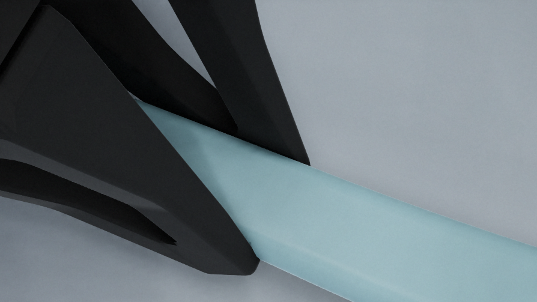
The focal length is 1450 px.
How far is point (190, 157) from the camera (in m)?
0.266
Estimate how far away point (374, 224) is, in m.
0.259
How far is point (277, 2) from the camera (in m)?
0.322
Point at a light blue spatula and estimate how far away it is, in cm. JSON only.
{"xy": [415, 290], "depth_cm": 25.4}
